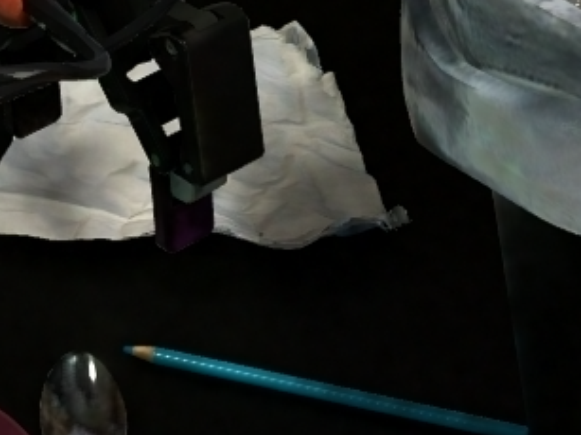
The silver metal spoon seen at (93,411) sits 1.31 m from the camera.
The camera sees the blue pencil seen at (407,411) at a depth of 1.32 m.
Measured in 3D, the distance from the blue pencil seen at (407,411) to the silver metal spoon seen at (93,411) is 0.13 m.
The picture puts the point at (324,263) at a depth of 1.40 m.
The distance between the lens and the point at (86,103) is 1.48 m.
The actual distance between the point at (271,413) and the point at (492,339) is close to 0.11 m.
